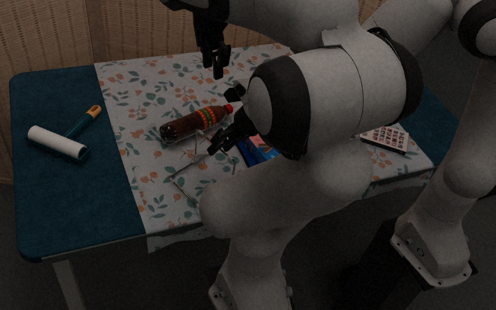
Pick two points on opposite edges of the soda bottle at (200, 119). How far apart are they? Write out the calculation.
Actual size ≈ 24.6 cm
Opposite edges: (160, 136), (232, 107)
Size in pixels = √((232 − 160)² + (136 − 107)²) = 78 px
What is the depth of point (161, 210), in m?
1.19
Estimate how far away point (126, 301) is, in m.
1.75
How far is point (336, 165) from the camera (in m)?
0.55
